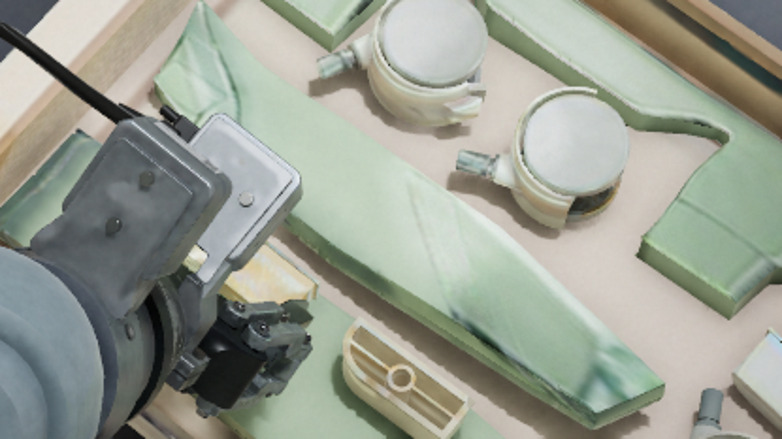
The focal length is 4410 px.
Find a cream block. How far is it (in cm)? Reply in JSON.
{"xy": [396, 368], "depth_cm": 171.7}
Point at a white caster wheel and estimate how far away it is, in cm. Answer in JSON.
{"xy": [568, 179], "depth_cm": 175.7}
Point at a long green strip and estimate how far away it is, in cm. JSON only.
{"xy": [417, 227], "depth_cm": 175.0}
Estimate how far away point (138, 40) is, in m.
1.799
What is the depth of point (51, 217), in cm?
176.2
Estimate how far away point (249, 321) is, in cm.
163.0
